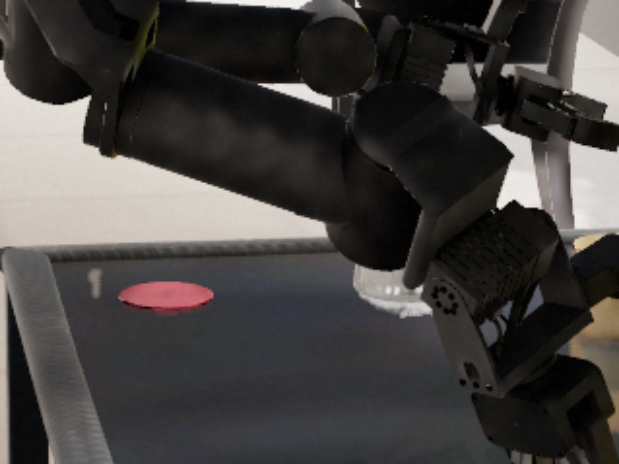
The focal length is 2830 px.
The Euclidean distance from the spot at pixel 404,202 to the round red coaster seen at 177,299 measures 3.0 feet.
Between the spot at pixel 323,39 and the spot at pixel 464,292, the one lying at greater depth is the spot at pixel 323,39.
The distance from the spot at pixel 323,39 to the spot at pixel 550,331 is 2.7 feet.
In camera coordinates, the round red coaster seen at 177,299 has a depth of 9.1 feet.
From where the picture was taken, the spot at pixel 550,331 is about 6.3 feet away.
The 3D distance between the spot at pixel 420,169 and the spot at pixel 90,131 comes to 0.8 feet.
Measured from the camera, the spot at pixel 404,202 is 6.1 feet away.
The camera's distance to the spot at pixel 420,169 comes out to 6.0 feet.
